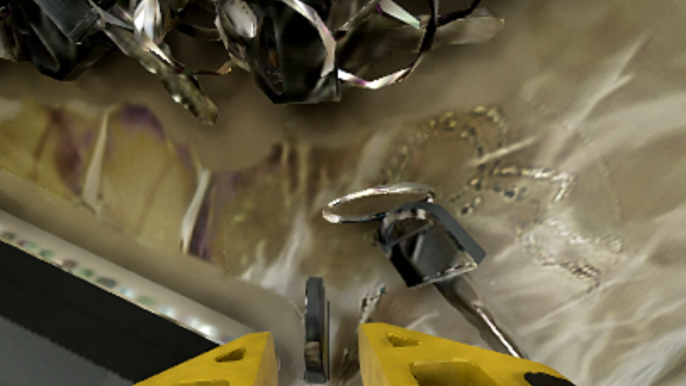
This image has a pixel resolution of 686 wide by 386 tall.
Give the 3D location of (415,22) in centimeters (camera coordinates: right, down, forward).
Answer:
(1.3, -3.2, 8.5)

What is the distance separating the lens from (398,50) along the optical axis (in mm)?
88

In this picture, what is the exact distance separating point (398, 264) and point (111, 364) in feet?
0.342

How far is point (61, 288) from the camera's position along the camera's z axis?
11.9 cm

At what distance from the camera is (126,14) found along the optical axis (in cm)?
9.0

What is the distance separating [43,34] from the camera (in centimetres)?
9.3

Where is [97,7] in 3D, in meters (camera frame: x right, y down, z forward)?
(-0.052, -0.039, 0.086)

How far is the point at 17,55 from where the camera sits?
0.098m

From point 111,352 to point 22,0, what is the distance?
0.104m

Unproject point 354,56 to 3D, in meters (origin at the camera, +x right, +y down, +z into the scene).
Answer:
(0.002, -0.027, 0.089)

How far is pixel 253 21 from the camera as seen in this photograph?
8.5cm

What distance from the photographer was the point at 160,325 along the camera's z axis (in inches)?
4.60

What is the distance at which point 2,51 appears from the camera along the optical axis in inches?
3.86

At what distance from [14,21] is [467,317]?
5.07 inches

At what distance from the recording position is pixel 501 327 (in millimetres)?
97
